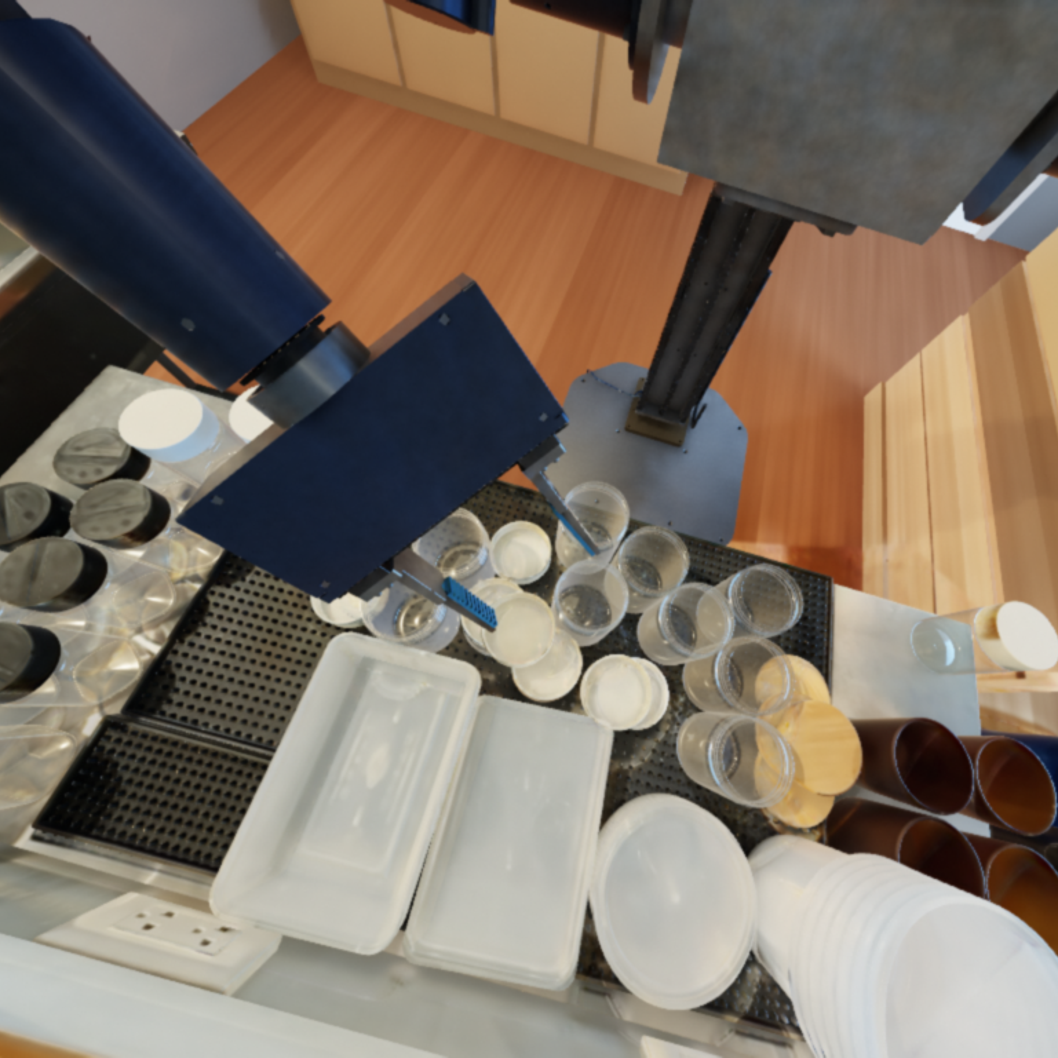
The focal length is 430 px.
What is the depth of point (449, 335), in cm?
17.5
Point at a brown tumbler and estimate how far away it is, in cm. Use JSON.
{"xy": [889, 761], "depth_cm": 34.1}
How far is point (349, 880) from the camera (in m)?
0.314
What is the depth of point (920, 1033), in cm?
26.6
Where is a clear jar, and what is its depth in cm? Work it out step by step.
Location: (106, 657)
Opposite edges: (71, 628), (71, 706)
Size in the image = 706 - 628 = 78 px
Actual size: about 6.3 cm
Distance = focal length * actual size / size in the image = 430 * 6.3 / 78 = 34.7 cm
